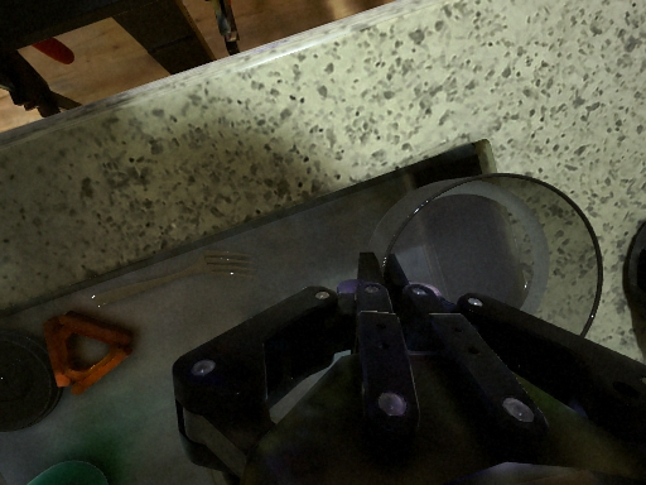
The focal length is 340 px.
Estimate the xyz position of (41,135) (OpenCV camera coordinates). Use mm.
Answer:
(-151, -57, 185)

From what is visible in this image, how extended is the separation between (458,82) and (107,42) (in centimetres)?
109.5

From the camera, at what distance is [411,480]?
0.062 metres

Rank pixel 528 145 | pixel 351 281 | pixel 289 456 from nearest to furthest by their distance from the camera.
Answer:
1. pixel 289 456
2. pixel 351 281
3. pixel 528 145

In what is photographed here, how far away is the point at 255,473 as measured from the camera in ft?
0.211

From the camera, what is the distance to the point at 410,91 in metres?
0.200

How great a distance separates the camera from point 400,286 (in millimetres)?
134

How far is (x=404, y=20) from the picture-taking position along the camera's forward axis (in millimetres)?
194

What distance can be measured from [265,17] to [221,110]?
0.965 metres

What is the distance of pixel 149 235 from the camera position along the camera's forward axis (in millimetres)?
198

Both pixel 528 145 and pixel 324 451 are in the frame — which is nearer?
pixel 324 451

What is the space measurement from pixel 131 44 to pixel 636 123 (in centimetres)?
113.0

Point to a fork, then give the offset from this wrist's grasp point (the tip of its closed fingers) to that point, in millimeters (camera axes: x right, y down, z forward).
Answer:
(110, 298), offset (-240, 42, 175)

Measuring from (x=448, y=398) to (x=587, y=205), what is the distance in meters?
0.207

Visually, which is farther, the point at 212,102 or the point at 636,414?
the point at 212,102

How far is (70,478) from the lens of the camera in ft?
1.129

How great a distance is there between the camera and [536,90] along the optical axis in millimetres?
207

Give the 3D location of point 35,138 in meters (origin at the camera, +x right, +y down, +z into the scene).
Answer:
(-0.154, -0.056, 0.185)
